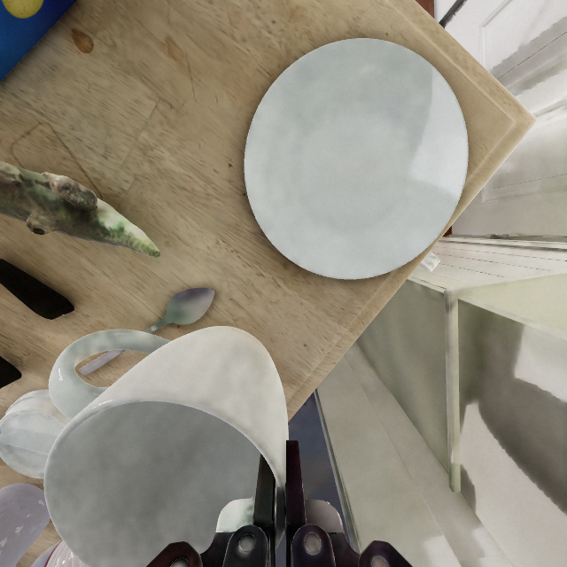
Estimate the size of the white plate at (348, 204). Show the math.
Physical size ~ 17.2 cm
Edges: (244, 158), (467, 158)
Size in pixels = 467 - 244 = 223 px
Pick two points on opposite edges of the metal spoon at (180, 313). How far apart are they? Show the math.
Physical size ~ 2.7 cm
Edges: (169, 301), (190, 323)
Size in pixels = sqrt((190 - 169)**2 + (323 - 301)**2) = 30 px
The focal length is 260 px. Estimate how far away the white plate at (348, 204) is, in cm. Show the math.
Distance from the camera = focal length * physical size / size in pixels = 260 * 17.2 / 223 = 20.1 cm
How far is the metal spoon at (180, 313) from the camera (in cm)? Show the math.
Distance from the camera = focal length * physical size / size in pixels = 260 * 2.7 / 30 = 23.4 cm
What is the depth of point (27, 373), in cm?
25.2
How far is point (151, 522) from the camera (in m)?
0.128
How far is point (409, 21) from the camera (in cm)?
19.9
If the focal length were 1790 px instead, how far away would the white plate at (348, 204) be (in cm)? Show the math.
Distance from the camera = focal length * physical size / size in pixels = 1790 * 17.2 / 223 = 138.1 cm
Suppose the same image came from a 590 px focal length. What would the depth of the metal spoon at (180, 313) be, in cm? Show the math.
Distance from the camera = focal length * physical size / size in pixels = 590 * 2.7 / 30 = 53.1 cm
